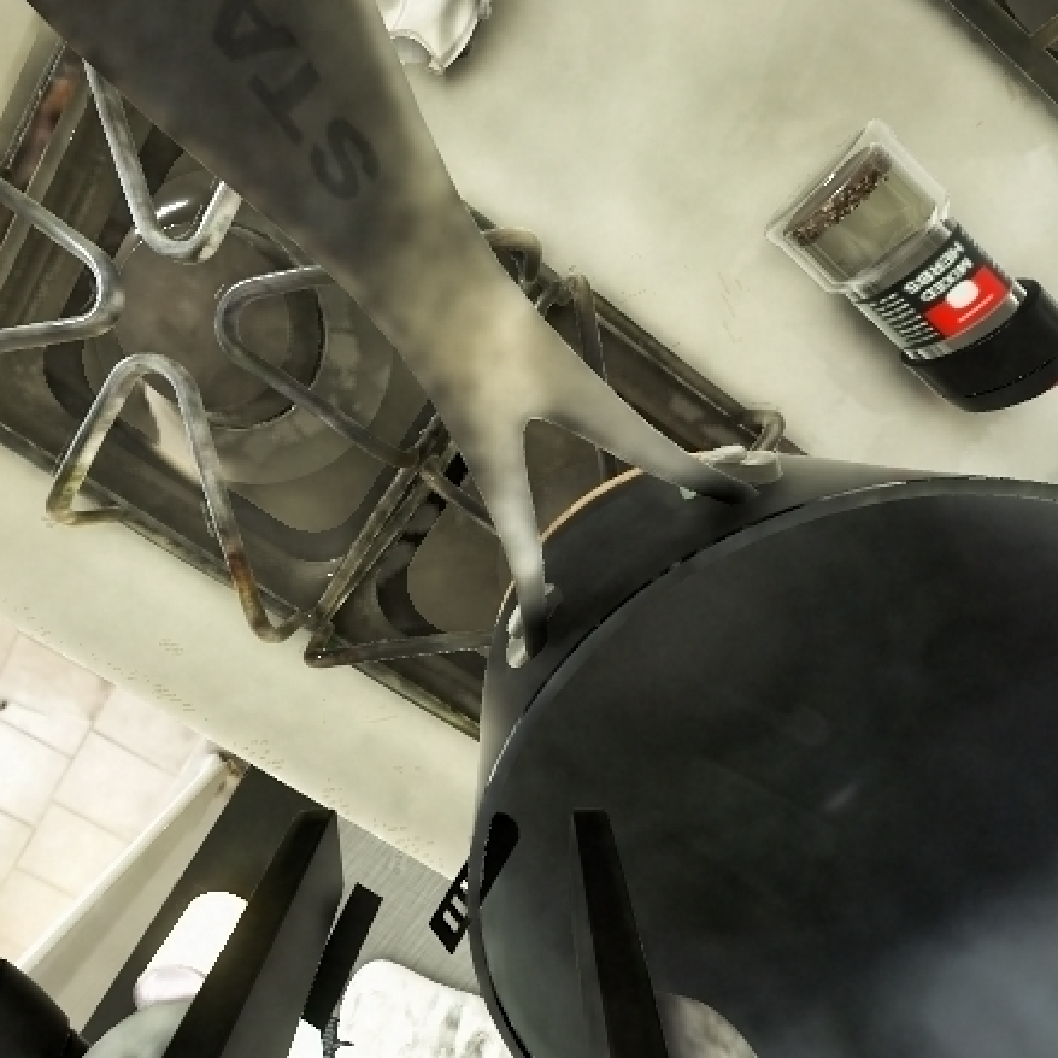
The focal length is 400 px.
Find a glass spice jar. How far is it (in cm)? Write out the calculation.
Location: (849, 232)
Edge pixels: (814, 168), (1043, 395)
Size in pixels = sqrt((1043 - 814)^2 + (395 - 168)^2) = 322 px
Physical size ≈ 12.1 cm
Distance from the camera = focal length * physical size / size in pixels = 400 * 12.1 / 322 = 15.0 cm
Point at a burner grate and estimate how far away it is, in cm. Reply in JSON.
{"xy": [451, 642], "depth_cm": 17.1}
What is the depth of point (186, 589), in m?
0.209
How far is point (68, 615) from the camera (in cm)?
19.9
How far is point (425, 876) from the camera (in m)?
0.425
